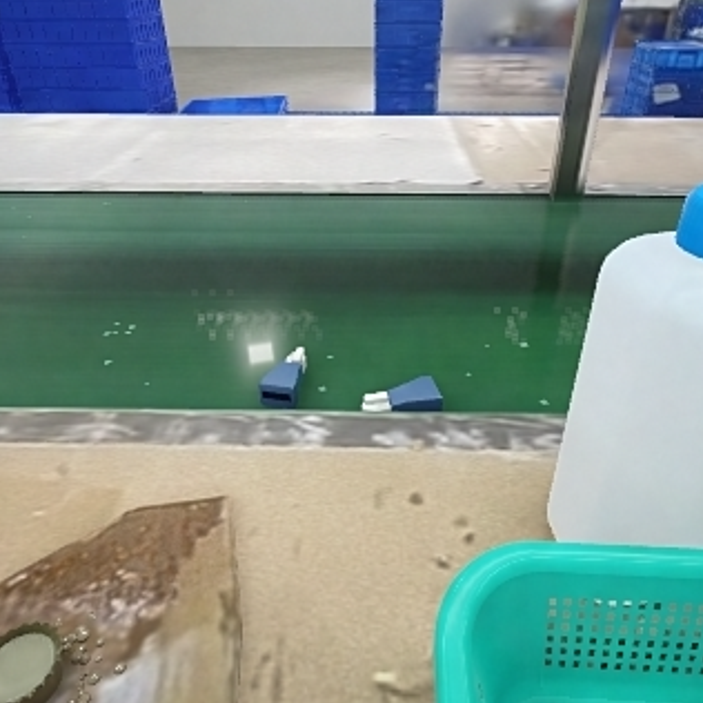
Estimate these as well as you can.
[INFO] farther object (the spot at (63, 523) | the spot at (394, 268)): spot at (394, 268)
[INFO] camera-to-spot at (214, 406) distance (mm): 388
[INFO] distance camera to the spot at (152, 632) (mm): 255
[INFO] straight-line distance the spot at (196, 468) to the spot at (18, 446) (mm): 108
[INFO] measured distance the spot at (152, 632) to the spot at (63, 523) (mm): 83
[INFO] the spot at (18, 446) depth (from camera) (mm): 348
[INFO] the spot at (132, 470) range from camera (mm): 330
[INFO] the spot at (196, 468) camera distance (mm): 330
